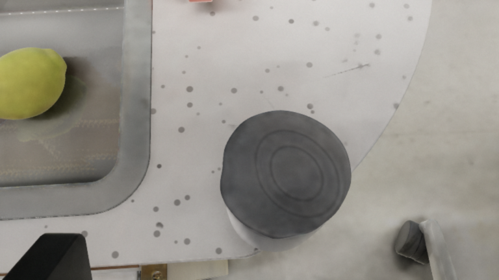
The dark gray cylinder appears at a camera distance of 13 centimetres.
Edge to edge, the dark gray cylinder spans 5 centimetres.
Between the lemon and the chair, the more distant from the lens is the chair.
